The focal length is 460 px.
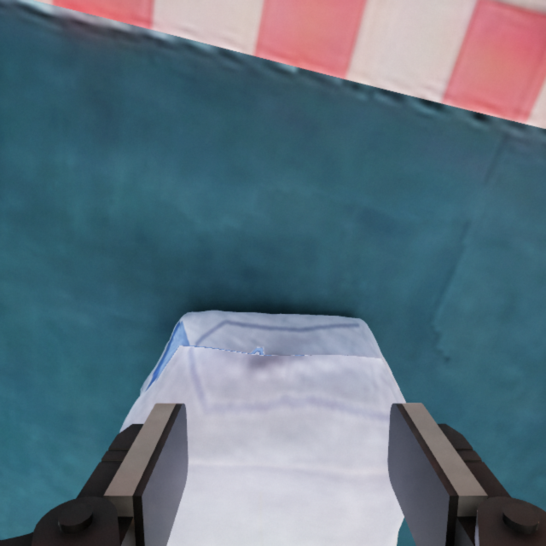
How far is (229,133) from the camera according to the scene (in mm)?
200

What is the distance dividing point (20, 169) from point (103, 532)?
186mm

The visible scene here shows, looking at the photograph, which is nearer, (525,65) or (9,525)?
(525,65)

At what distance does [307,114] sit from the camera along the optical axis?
19.6cm

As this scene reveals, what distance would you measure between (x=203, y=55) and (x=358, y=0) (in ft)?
0.212

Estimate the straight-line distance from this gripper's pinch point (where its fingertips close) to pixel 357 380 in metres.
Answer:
0.065

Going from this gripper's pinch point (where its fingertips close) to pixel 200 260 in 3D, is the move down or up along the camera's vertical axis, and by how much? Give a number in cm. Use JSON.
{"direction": "up", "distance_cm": 4.9}

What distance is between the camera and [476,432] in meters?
0.274

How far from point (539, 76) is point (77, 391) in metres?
0.279

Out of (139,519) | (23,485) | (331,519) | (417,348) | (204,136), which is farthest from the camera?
(23,485)

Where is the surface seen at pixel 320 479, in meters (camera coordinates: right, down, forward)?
(0.016, 0.069, 0.152)

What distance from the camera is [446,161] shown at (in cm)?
20.4

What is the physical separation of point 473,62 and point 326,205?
0.083 meters

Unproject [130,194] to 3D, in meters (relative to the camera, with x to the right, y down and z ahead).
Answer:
(-0.066, -0.037, 0.212)

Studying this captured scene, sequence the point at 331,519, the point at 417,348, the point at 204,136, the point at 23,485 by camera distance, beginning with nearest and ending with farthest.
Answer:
1. the point at 331,519
2. the point at 204,136
3. the point at 417,348
4. the point at 23,485

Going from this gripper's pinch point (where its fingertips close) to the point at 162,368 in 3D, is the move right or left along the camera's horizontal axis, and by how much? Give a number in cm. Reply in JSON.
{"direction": "left", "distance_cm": 4.7}

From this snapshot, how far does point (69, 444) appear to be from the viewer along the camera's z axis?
0.925 ft

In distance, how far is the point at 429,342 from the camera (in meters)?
0.246

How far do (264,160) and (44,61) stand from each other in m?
0.099

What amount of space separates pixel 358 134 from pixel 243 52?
59 mm

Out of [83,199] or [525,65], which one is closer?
[525,65]

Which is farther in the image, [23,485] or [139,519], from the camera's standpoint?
[23,485]

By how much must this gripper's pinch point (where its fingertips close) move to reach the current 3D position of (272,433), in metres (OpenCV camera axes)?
(-0.004, 0.013, 0.045)

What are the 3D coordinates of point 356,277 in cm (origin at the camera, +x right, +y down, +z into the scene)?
(4.2, 0.2, 23.0)

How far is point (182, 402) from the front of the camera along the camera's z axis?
0.166 m

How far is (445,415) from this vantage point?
0.268 meters

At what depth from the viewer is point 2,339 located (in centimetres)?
24.8
